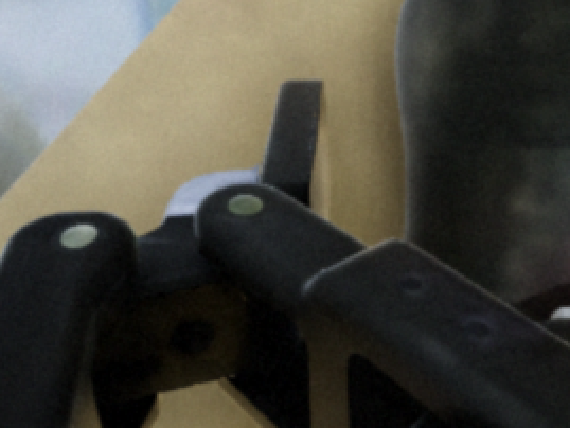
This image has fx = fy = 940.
How far is point [113, 323] from me, looking through this camera?
I'd say 4 inches.
How much is the distance from point [342, 3] to point [263, 287]?
The distance is about 4 inches.
How far is point [263, 287] from where the picture was taken?
It's roughly 4 inches from the lens.
depth of point [429, 399]
It's 3 inches away.
